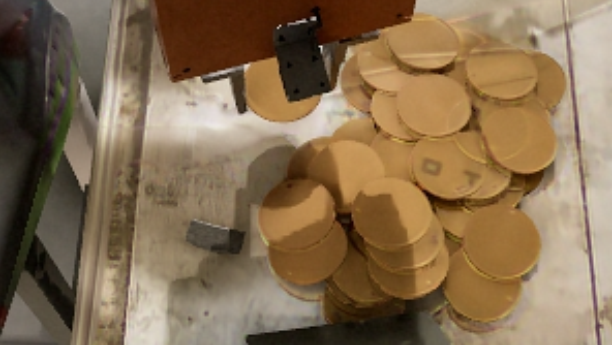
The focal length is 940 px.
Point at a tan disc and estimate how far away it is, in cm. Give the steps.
Pixel: (453, 178)
Endpoints: (411, 171), (487, 162)
Size in the image = √((487 - 411)² + (171 - 162)²) = 77 px
Real size ≈ 5.7 cm
Depth = focal length · real size / size in the image = 940 · 5.7 / 77 = 69.6 cm
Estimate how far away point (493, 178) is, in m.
0.68
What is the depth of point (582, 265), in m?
0.67
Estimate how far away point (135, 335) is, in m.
0.65
